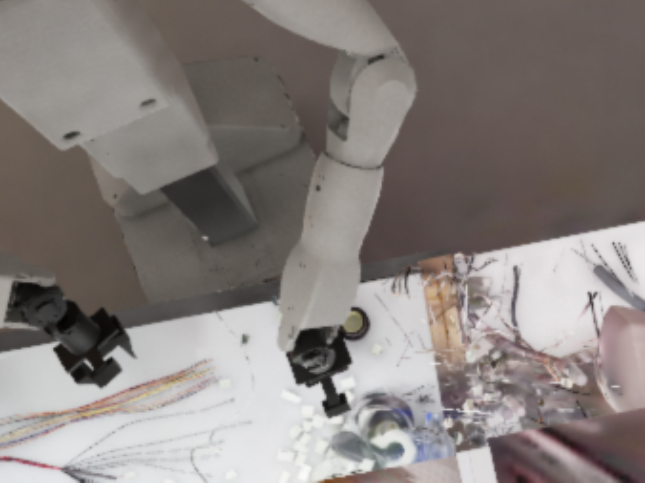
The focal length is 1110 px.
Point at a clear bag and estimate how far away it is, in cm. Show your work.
Location: (390, 441)
Endpoints: (368, 447), (406, 416)
Apparent span = √((406 - 368)² + (447 - 416)²) = 49 px
Real span ≈ 8.5 cm
Distance = focal length · real span / apparent span = 1110 · 8.5 / 49 = 192.6 cm
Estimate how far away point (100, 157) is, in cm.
185.8
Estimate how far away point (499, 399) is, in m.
1.723
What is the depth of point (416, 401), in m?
1.945
